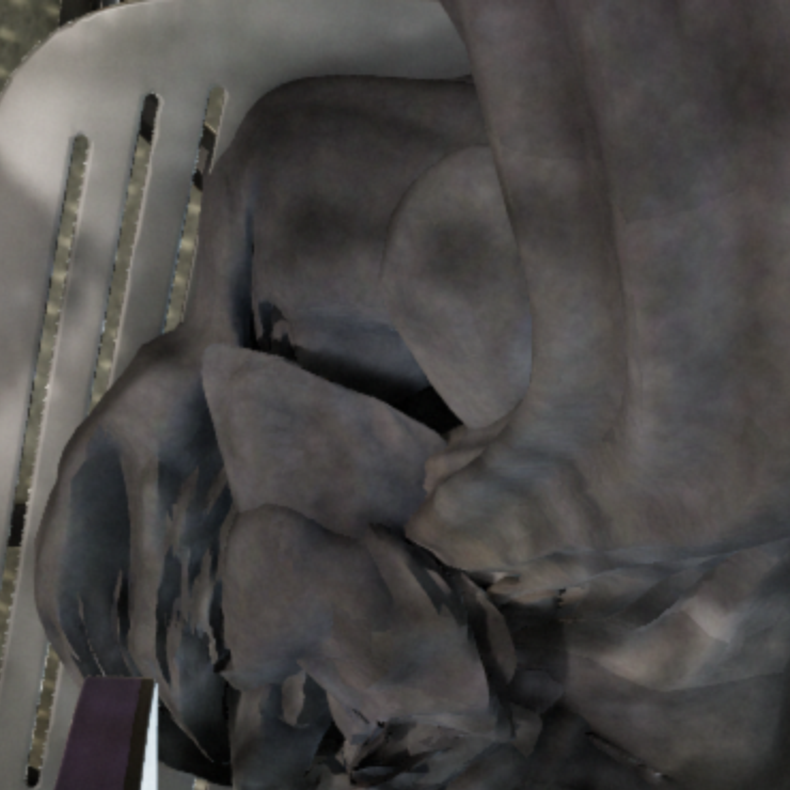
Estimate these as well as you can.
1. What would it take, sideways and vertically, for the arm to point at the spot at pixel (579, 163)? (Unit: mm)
Right: 38 millimeters, then up: 34 millimeters.
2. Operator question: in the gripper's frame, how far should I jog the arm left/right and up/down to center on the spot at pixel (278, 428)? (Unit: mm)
Left: 27 millimeters, then down: 90 millimeters.
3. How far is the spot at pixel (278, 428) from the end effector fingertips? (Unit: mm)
429 millimeters.
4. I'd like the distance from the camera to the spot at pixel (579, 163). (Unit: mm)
356 millimeters.
